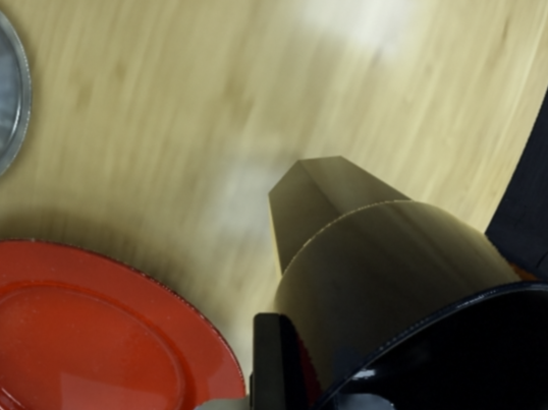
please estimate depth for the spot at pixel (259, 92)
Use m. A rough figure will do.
about 0.21 metres
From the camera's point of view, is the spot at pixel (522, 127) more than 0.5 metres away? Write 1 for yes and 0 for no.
0
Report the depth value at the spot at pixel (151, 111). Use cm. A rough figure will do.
about 20 centimetres
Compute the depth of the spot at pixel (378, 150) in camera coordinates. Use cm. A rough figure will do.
about 23 centimetres
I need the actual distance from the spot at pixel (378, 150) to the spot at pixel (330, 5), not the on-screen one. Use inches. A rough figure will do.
about 3 inches
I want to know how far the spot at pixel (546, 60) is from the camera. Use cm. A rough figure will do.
about 22 centimetres
